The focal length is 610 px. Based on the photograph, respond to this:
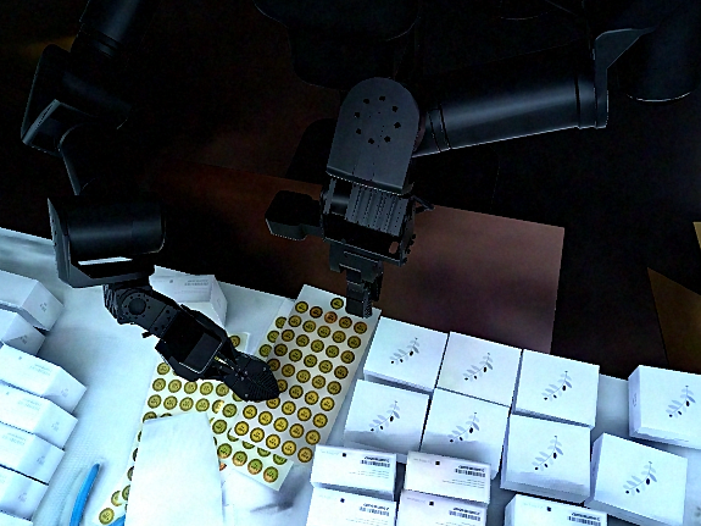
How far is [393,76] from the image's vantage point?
1.013 metres

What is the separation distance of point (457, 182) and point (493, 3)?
0.916 m

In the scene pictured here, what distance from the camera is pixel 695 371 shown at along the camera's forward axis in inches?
55.28

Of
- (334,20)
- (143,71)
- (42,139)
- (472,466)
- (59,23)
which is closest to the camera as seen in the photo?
(472,466)

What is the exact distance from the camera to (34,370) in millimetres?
848

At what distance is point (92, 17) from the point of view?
837mm

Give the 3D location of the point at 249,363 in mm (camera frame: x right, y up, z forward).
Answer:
(-141, -139, 838)

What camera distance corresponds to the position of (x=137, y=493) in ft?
2.702

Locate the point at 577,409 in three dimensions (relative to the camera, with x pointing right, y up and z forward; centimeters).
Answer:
(30.3, -19.6, 81.3)

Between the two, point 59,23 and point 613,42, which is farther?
point 59,23

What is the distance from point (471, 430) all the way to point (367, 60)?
0.575 meters

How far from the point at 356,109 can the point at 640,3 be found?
244 mm

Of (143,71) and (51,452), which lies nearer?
(51,452)

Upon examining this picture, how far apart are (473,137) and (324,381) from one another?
464 millimetres

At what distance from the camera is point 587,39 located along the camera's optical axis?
536mm

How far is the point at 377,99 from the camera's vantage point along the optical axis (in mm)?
543

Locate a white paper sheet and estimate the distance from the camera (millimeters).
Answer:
[171, 489], 829 millimeters

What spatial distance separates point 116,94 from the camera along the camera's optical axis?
849 millimetres
